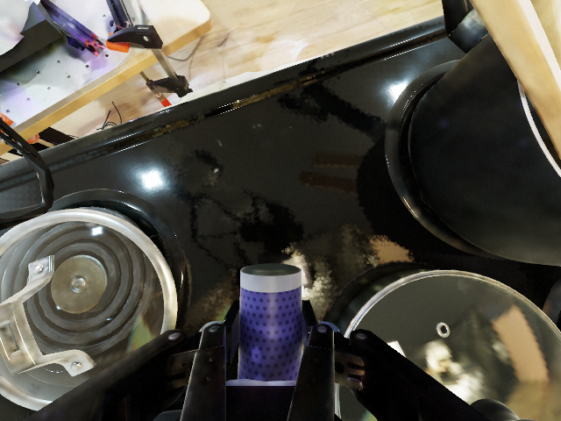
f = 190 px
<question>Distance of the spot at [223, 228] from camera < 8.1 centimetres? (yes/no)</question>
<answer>no</answer>
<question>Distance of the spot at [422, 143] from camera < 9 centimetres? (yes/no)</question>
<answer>no</answer>
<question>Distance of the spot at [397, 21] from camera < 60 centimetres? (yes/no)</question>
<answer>no</answer>
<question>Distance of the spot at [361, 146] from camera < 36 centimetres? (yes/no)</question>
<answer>yes</answer>
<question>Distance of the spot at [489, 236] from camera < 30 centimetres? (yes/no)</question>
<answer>yes</answer>
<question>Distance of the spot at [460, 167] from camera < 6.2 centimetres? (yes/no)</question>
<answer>no</answer>
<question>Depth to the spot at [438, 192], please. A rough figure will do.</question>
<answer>Depth: 16 centimetres.</answer>
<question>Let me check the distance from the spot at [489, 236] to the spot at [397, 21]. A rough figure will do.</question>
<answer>approx 189 centimetres</answer>
